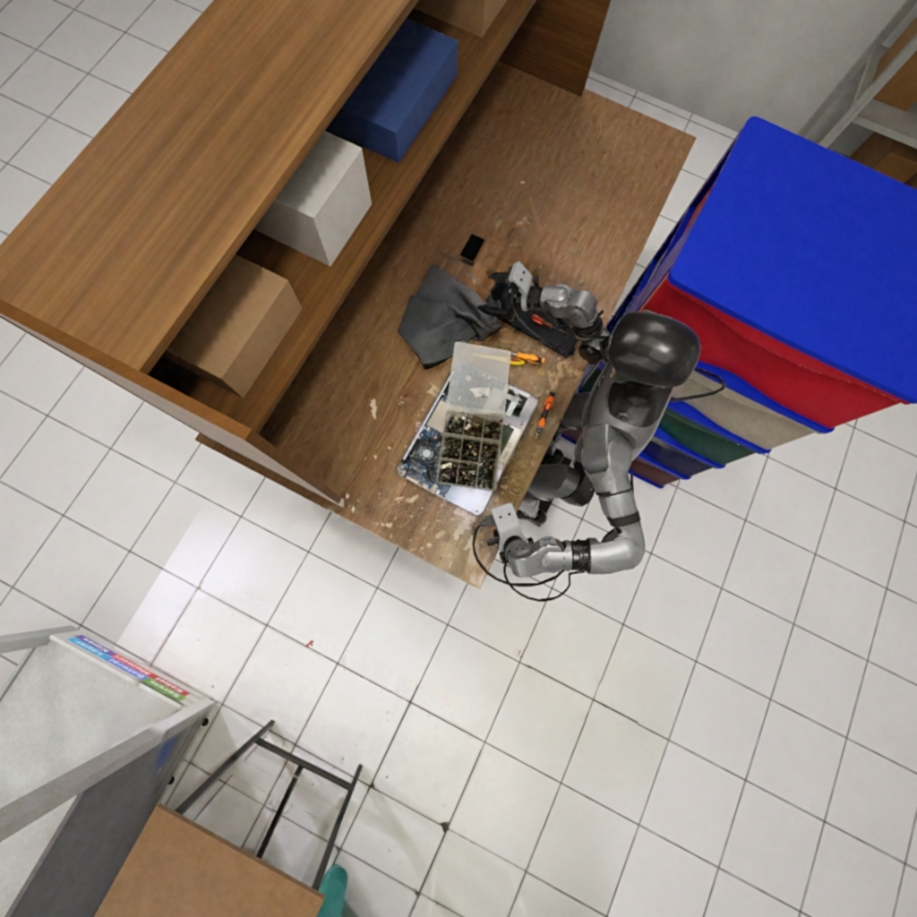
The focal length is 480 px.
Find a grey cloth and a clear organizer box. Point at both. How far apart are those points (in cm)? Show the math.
Grey cloth: pixel (447, 303), depth ≈ 124.1 cm
Clear organizer box: pixel (485, 387), depth ≈ 122.9 cm
Difference across the image ≈ 24.1 cm
Depth difference = 124.1 - 122.9 = 1.2 cm
Distance = √(difference across the image² + depth difference²) = √(24.1² + 1.2²) = 24.1 cm
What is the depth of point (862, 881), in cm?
170.7
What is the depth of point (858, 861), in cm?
172.1
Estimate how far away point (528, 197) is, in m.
1.40
